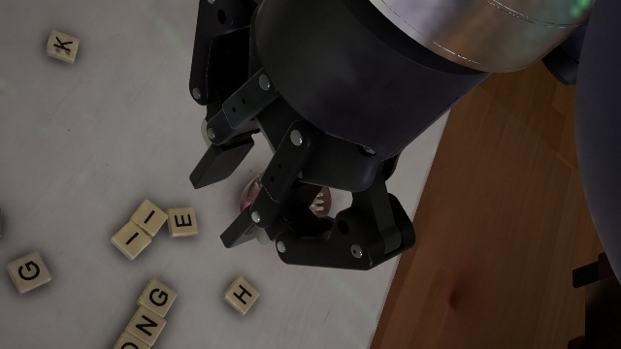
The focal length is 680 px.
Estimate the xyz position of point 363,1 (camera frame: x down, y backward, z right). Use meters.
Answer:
(-0.049, -0.195, 0.015)

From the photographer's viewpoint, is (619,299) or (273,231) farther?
(619,299)

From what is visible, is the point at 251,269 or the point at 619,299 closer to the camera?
the point at 251,269

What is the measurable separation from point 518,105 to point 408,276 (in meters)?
0.665

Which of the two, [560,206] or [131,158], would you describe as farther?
[560,206]

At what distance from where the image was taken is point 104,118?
18.52 inches

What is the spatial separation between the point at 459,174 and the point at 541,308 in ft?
1.144

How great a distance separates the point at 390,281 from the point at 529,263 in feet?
3.626

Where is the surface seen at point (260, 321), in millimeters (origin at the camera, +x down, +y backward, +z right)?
(100, -468, -34)

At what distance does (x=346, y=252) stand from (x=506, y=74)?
166.1 centimetres

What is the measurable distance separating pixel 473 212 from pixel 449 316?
26.7cm

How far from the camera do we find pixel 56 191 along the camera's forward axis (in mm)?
433

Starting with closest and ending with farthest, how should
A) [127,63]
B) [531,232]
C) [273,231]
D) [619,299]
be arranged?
[273,231] → [127,63] → [619,299] → [531,232]

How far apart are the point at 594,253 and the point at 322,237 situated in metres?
1.590

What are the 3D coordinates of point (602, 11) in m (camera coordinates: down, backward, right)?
(-0.020, -0.082, 0.035)

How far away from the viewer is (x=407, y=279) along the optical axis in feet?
4.459

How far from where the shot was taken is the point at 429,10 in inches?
6.68

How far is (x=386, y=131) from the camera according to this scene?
223 millimetres

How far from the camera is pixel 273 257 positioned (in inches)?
19.44

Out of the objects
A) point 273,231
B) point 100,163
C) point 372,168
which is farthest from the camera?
point 100,163

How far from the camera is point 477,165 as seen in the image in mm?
1606

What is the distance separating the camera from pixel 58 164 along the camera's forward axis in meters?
0.441

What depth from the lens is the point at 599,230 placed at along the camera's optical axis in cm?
9.2
